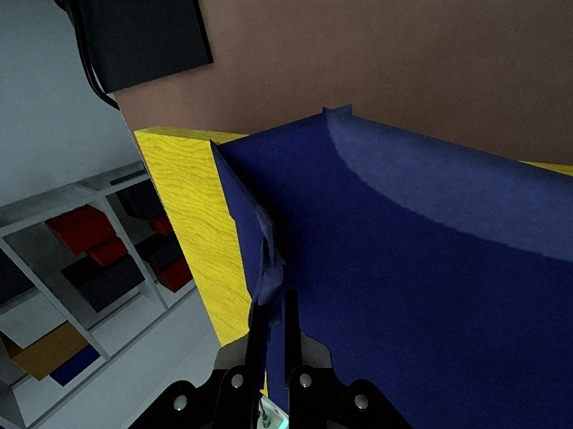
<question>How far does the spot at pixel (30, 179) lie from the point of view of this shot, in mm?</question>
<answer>1356 mm</answer>
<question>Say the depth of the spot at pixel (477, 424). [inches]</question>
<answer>5.1 in</answer>
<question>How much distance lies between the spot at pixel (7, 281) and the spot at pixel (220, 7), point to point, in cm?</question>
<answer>165.4 cm</answer>
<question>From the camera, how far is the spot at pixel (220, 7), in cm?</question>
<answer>18.4 cm</answer>
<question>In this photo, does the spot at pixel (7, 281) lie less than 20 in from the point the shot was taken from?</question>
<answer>no</answer>
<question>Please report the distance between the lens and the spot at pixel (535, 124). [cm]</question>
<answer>12.1 cm</answer>
